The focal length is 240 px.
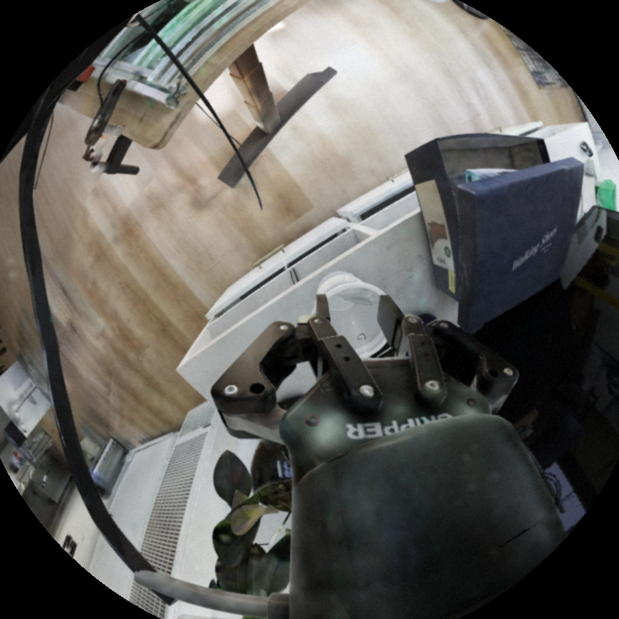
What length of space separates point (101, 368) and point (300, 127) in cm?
197.2

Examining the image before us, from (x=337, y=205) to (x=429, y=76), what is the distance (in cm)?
89.6

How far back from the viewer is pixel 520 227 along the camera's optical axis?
227 mm

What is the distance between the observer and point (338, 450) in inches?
2.41

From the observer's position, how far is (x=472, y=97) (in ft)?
2.192

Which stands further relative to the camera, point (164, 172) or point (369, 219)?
point (164, 172)

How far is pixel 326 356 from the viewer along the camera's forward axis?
9.7 centimetres

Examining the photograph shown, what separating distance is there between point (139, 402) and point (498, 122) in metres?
2.991

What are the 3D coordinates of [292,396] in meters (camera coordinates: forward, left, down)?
(0.530, 0.041, 0.203)

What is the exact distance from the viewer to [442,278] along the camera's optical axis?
0.389 meters

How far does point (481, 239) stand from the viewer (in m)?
0.238

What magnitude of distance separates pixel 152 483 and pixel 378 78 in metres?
2.687

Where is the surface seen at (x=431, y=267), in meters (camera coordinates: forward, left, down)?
(0.428, -0.246, -0.084)

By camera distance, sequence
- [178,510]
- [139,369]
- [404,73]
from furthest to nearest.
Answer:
[139,369], [404,73], [178,510]

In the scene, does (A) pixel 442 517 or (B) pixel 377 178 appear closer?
(A) pixel 442 517

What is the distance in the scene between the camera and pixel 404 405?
2.97 inches

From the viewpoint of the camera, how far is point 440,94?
689 mm

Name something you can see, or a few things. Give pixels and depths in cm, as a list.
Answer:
- dark blue box (527, 216): 21.4 cm
